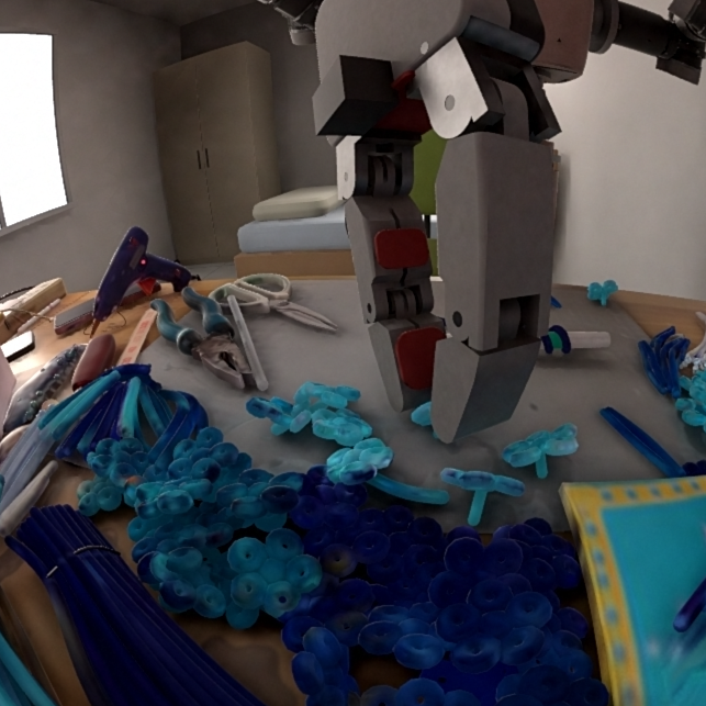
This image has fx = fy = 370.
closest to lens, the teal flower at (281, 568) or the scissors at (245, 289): The teal flower
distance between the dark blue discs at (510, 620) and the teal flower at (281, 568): 76 millimeters
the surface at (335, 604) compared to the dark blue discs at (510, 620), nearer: The dark blue discs at (510, 620)
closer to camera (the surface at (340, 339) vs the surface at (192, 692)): The surface at (192, 692)
